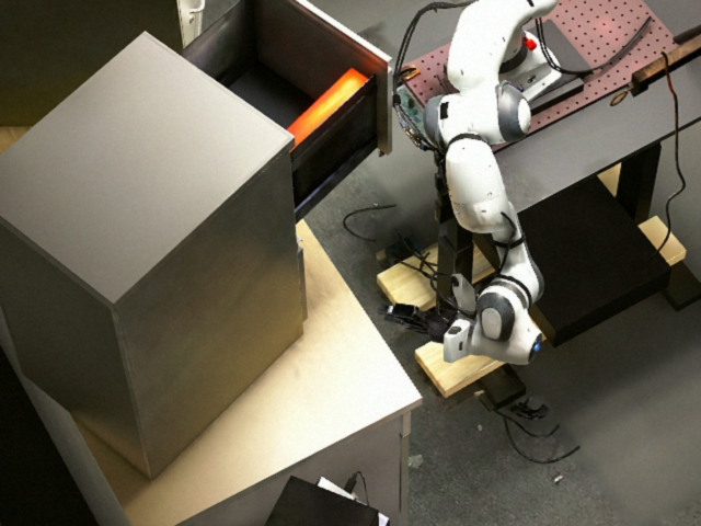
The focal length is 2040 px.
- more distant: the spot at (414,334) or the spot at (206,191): the spot at (414,334)
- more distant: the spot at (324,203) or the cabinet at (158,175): the spot at (324,203)
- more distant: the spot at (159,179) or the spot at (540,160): the spot at (540,160)
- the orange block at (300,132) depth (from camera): 382 cm
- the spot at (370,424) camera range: 414 cm
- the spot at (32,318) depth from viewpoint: 390 cm
